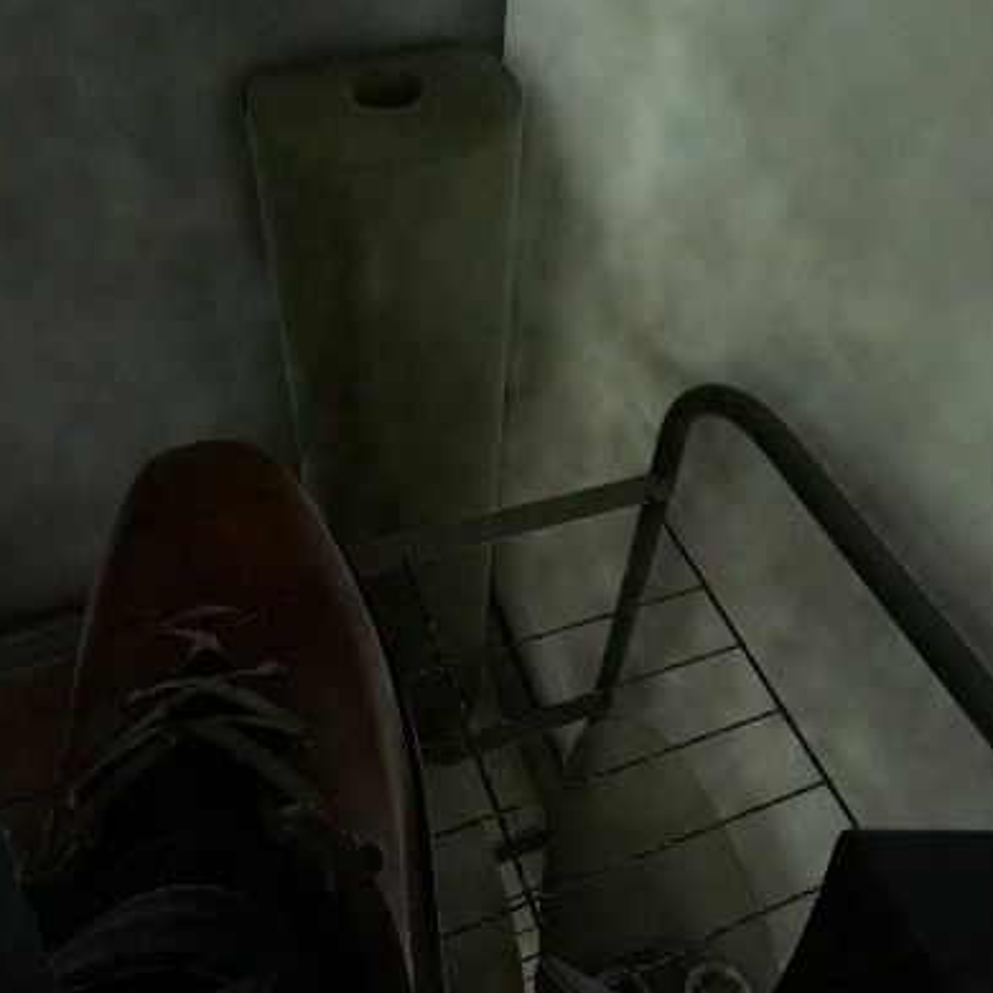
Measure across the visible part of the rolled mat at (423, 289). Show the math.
Real span ≈ 13.3 cm
Edge pixels: (277, 312), (511, 276)
Apparent span = √((511 − 277)² + (312 − 276)²) = 237 px
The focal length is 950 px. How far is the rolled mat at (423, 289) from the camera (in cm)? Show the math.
Distance = focal length × real span ÷ apparent span = 950 × 13.3 ÷ 237 = 53.3 cm
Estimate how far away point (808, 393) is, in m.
0.331
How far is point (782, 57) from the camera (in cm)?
30.5
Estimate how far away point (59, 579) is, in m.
0.695
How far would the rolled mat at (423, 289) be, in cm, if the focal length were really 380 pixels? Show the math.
Distance = focal length × real span ÷ apparent span = 380 × 13.3 ÷ 237 = 21.3 cm
